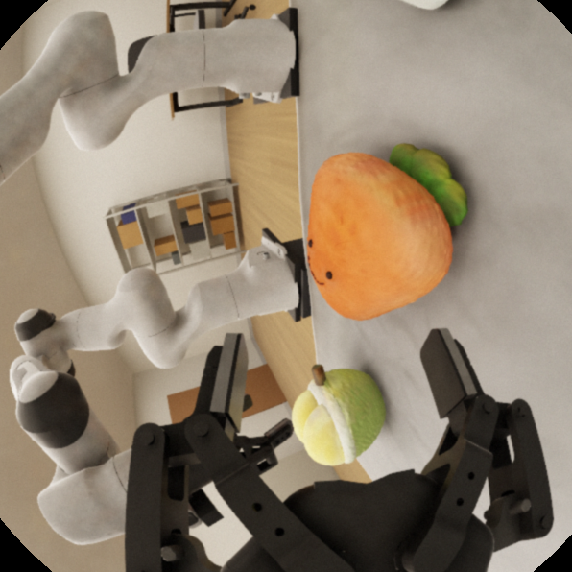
Which has the larger depth value, point (320,395) or point (163,434)?
Point (320,395).

Looking at this photo, what's the depth of point (529,115) in inches?
3.5 inches.

Give me the range from the camera to the orange carrot plush toy at (403,230). Give it in inches.
6.5 inches.

Compute the depth of point (431,320) in camera coordinates. Give it in inches.
9.7 inches.

Quick one: depth of point (469,432) in inches?
2.4 inches.

